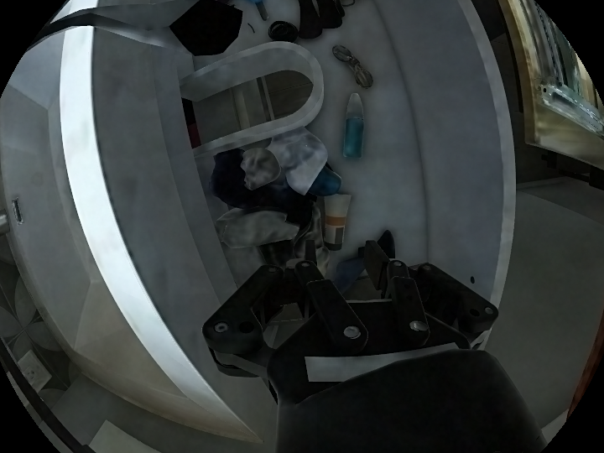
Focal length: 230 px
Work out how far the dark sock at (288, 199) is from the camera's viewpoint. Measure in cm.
31.1 centimetres
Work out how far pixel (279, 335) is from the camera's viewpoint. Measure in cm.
37.5 centimetres
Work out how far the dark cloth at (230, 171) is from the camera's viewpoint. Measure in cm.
29.2 centimetres
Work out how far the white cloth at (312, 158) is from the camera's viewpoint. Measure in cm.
27.2 centimetres
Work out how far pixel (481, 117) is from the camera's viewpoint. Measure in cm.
13.8 centimetres
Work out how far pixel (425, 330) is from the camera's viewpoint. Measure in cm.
6.8 centimetres
